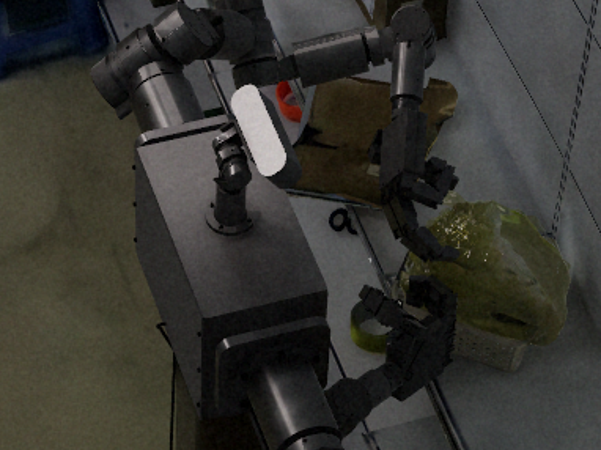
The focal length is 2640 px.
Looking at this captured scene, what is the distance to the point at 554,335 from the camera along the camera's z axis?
13.233 ft

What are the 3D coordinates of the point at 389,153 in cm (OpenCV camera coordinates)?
(13.5, -10.9, 399.3)

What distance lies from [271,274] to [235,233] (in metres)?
0.082

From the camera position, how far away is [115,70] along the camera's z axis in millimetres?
3826

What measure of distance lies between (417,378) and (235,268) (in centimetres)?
57.2

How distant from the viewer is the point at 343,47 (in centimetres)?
406.8

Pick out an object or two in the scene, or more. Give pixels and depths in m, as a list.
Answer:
- white plastic basket (507, 348): 4.081 m

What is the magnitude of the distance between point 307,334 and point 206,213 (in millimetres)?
223

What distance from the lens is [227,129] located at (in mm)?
3459

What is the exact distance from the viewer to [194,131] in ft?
12.034

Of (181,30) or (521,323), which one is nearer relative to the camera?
(181,30)

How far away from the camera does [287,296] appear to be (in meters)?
3.454

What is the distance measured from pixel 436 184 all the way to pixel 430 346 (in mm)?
243

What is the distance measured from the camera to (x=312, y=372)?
3.464 m

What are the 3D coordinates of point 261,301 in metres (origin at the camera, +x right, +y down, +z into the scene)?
(-0.050, 0.100, 3.447)

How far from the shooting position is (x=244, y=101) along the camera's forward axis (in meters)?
3.458

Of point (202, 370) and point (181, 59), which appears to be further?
point (181, 59)
